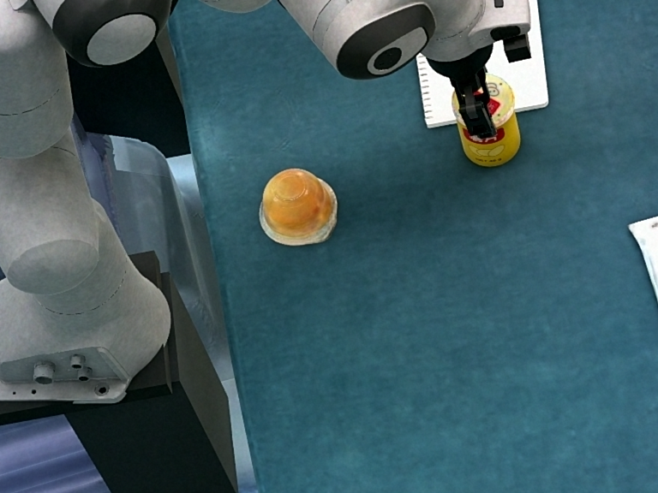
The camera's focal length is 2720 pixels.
The straight-line distance between the orange jelly cup at pixel (296, 201) and pixel (421, 169) is 0.5 feet.
The straight-line distance between pixel (458, 142) and pixel (433, 241) is 0.4 feet.
The straight-line distance between pixel (600, 108) and pixel (308, 356) is 1.4 feet.
The straight-line distance between pixel (11, 81) and pixel (296, 68) is 2.3 feet.
